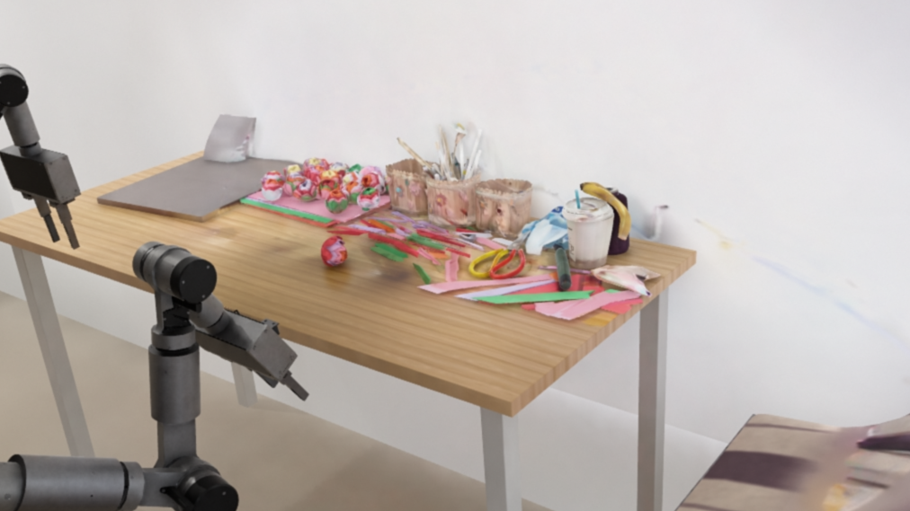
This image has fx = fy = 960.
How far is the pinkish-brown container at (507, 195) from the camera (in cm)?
188.5
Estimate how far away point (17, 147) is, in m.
1.737
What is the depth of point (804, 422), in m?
1.671
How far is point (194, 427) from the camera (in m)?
1.220
